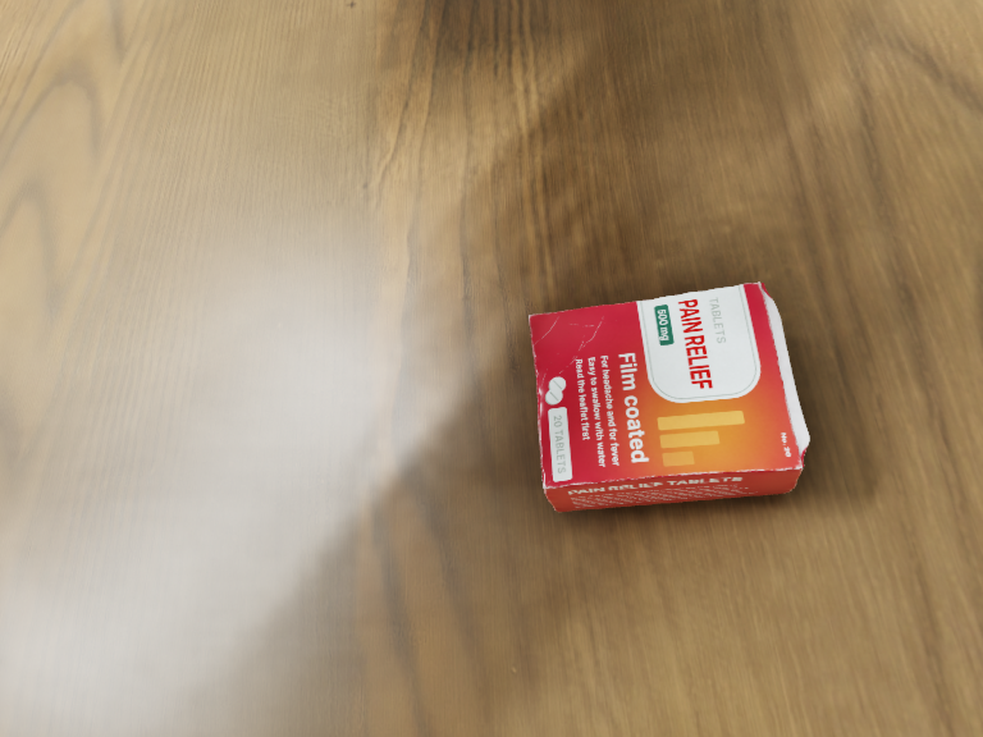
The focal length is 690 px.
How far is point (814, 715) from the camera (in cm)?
21.8
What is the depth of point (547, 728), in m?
0.23
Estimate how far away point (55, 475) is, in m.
0.33
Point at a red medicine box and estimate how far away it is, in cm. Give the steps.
Pixel: (712, 429)
Edges: (537, 408), (794, 385)
Size in the image = √((794 − 537)² + (408 − 385)²) = 258 px
True size ≈ 8.6 cm
Distance = focal length × true size / size in the image = 690 × 8.6 / 258 = 23.0 cm
